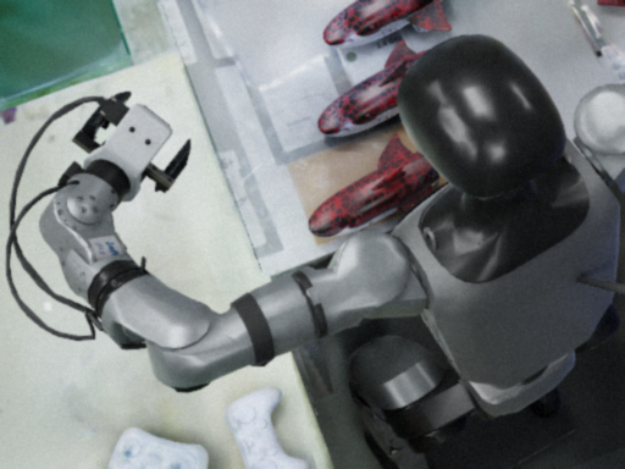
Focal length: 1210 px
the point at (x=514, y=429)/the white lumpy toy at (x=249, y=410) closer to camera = white lumpy toy at (x=249, y=410)
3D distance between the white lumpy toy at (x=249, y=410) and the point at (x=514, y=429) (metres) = 0.9
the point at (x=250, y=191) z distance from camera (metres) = 1.5
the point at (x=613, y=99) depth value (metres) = 1.1
